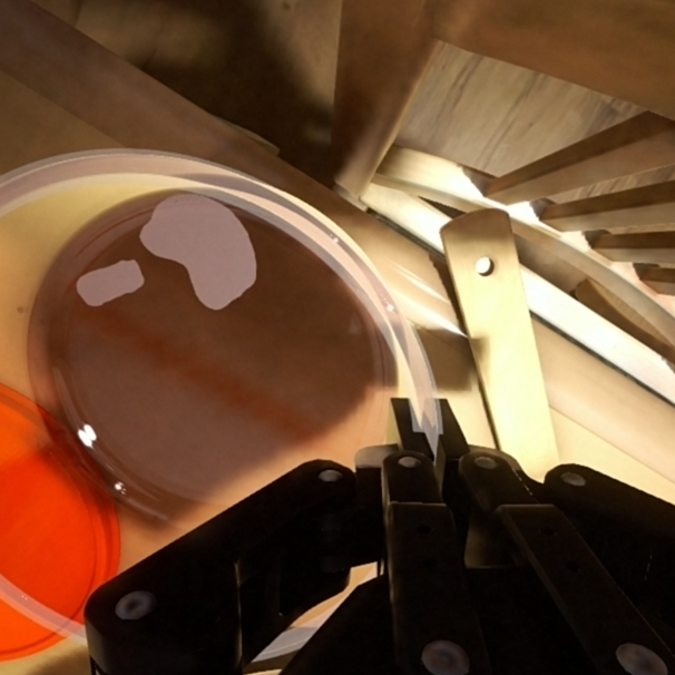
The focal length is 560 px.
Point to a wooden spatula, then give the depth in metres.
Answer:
(524, 434), 0.234 metres

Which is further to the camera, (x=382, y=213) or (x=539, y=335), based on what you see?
(x=382, y=213)

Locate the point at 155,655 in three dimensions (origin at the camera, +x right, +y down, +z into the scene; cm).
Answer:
(-2.5, 4.3, 7.6)

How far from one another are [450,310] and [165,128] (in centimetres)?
13.3

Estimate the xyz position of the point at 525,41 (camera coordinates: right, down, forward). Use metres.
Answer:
(0.049, -0.076, 0.148)

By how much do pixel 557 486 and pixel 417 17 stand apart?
125mm

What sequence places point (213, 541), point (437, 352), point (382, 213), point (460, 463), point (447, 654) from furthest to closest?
point (382, 213) > point (437, 352) > point (460, 463) > point (213, 541) > point (447, 654)

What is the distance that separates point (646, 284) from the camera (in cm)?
42.7

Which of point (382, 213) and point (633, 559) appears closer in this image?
point (633, 559)

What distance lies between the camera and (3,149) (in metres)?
0.226

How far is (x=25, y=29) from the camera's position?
0.717 feet

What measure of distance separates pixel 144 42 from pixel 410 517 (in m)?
1.033

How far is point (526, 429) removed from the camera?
0.766ft

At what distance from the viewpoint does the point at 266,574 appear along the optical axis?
101 mm

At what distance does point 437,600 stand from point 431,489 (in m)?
0.036

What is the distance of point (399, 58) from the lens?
184 mm

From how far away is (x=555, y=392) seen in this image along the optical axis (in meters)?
0.237

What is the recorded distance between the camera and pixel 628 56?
0.140 meters
